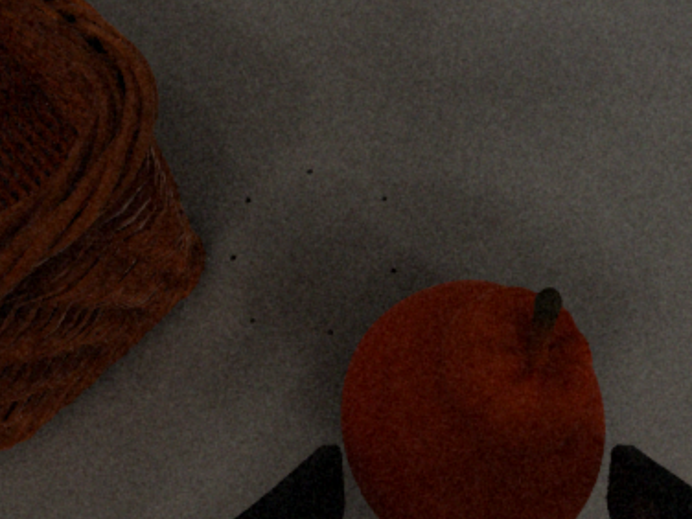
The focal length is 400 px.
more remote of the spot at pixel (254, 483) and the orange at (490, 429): The spot at pixel (254, 483).
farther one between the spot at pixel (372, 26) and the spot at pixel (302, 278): The spot at pixel (372, 26).
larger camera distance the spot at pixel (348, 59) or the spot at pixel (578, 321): The spot at pixel (348, 59).
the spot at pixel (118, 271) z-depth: 0.150 m.
